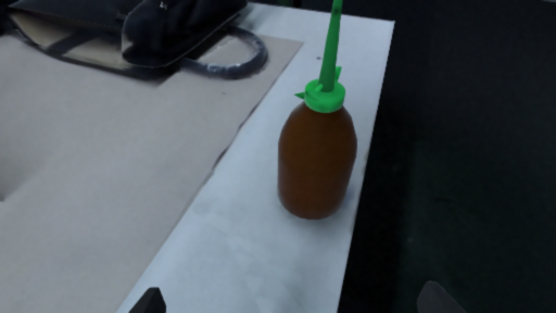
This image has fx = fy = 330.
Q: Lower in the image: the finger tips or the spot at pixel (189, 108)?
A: the finger tips
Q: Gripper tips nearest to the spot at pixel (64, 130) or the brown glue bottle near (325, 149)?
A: brown glue bottle near (325, 149)
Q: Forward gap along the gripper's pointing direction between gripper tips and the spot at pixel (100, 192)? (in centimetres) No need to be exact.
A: 16
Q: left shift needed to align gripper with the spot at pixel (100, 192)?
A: yep
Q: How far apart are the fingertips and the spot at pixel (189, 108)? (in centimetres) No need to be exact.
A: 31
